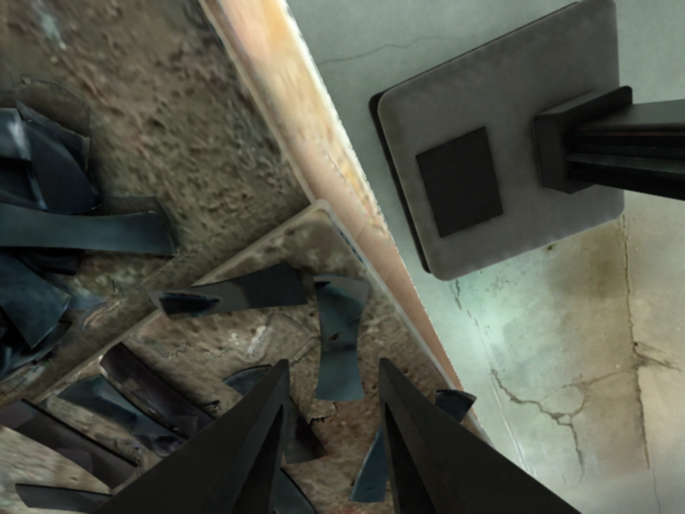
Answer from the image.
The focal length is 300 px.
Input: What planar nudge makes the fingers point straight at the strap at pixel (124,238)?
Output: 78 millimeters left, then 46 millimeters up.
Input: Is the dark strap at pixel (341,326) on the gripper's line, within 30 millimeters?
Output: Yes.
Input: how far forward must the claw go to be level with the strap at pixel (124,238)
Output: 21 millimeters.
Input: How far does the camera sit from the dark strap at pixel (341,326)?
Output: 113 millimeters.
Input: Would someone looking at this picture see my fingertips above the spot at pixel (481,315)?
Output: No.
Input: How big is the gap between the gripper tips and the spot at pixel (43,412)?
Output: 126 millimeters.
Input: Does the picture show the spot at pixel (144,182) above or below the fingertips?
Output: Above.
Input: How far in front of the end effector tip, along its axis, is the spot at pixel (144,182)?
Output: 26 millimeters.
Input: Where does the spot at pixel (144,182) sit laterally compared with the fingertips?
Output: 69 millimeters left.
